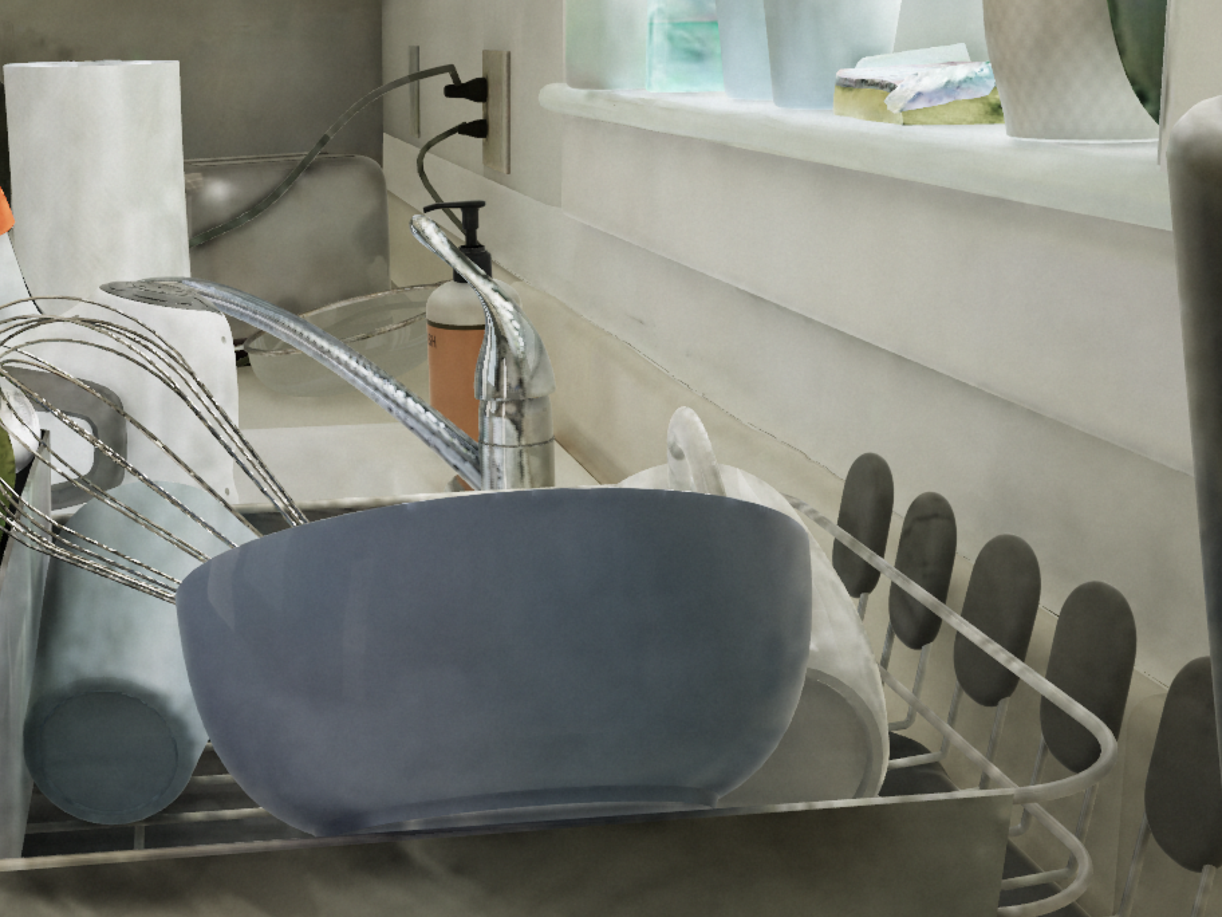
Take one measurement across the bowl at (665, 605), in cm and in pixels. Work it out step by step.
Actual span ≈ 15.2 cm
Edge pixels: (189, 679), (810, 635)
Apparent span = √((810 − 189)² + (679 − 635)²) = 623 px
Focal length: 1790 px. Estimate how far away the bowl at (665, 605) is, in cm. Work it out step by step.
Depth = focal length × actual span / apparent span = 1790 × 15.2 / 623 = 43.7 cm
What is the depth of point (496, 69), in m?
1.713
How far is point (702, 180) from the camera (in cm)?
106.4
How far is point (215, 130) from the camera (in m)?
2.576
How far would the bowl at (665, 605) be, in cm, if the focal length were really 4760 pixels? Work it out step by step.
Depth = focal length × actual span / apparent span = 4760 × 15.2 / 623 = 116.1 cm
